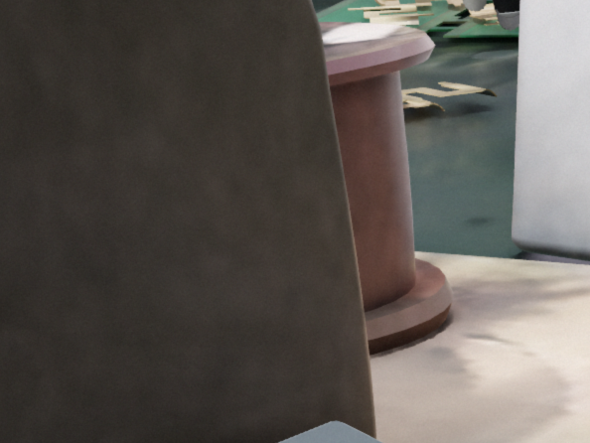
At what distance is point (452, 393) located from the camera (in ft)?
1.488

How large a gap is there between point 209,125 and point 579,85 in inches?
6.99

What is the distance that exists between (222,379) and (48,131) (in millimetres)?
47

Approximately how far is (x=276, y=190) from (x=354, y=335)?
0.088ft

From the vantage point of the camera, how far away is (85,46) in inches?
13.87

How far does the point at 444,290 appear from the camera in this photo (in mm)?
497

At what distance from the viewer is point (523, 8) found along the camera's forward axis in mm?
546

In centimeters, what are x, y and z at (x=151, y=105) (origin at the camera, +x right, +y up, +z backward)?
(-1.7, 1.4, -36.3)

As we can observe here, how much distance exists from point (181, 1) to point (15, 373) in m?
0.052

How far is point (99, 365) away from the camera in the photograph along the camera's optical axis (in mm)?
358

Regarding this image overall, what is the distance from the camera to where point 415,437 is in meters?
0.431

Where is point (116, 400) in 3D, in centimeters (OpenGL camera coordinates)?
(-2.1, -2.1, -36.1)

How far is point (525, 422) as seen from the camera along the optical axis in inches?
17.16

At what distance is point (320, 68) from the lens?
39.3cm

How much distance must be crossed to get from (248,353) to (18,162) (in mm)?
52

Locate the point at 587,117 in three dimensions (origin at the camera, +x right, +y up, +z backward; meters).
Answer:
(0.052, 0.019, -0.539)

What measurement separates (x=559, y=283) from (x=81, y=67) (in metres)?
0.185

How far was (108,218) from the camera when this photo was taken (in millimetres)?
358
